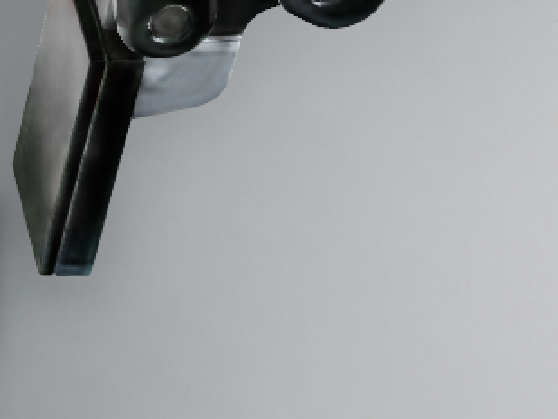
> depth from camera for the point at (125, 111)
44.7 centimeters
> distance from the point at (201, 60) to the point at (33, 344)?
4.7 centimeters
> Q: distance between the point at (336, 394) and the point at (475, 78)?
6.2 centimeters
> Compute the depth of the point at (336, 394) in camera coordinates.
47.9 centimeters
